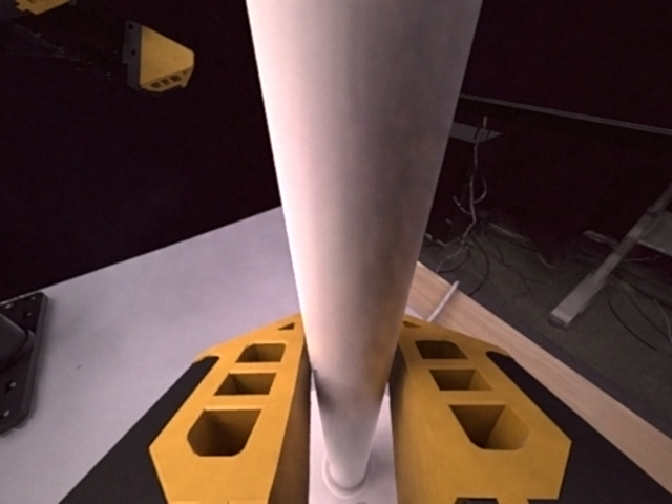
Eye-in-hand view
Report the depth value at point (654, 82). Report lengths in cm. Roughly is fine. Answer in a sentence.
The camera is 85 centimeters from point (654, 82).

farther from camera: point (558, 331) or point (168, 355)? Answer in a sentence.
The farther one is point (558, 331).

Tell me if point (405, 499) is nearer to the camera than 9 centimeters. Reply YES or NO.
YES

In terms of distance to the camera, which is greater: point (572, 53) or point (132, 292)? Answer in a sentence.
Point (572, 53) is more distant.

